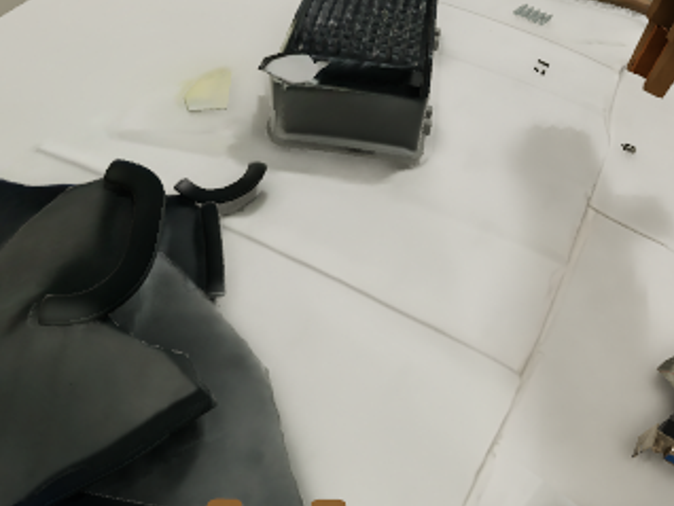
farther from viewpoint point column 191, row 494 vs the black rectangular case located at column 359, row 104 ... The black rectangular case located at column 359, row 104
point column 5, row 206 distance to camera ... 303 millimetres
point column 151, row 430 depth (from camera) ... 214 millimetres
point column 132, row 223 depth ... 267 millimetres
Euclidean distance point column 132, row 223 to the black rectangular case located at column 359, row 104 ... 135 millimetres
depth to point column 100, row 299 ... 238 millimetres
